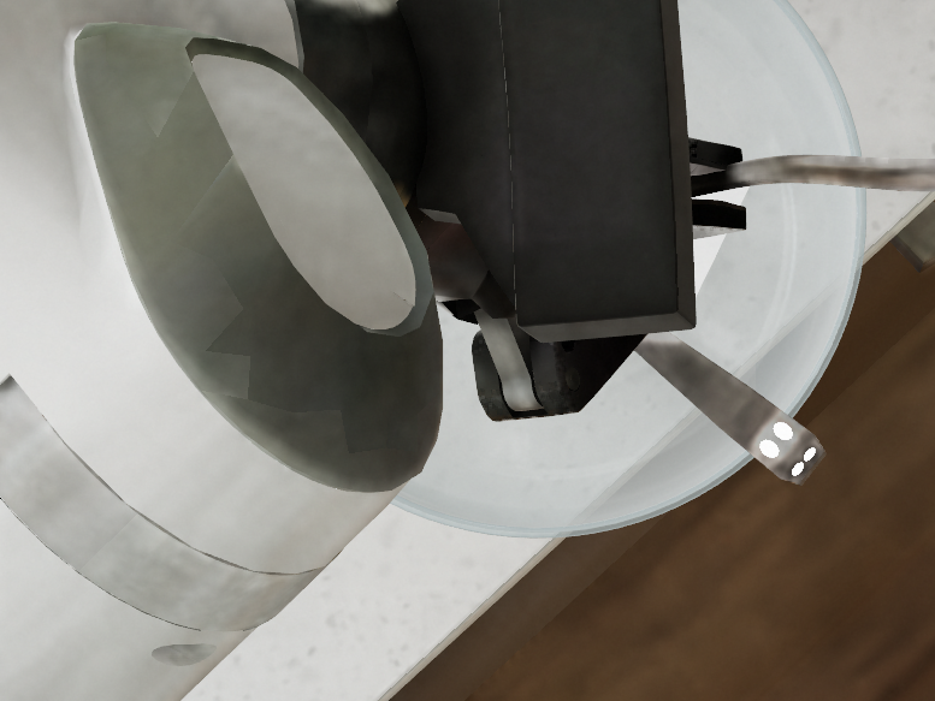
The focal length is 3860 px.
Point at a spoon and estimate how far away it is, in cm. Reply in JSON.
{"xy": [694, 373], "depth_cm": 105.7}
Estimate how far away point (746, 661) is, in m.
2.013
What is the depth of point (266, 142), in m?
0.765
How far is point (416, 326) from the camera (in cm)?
76.3
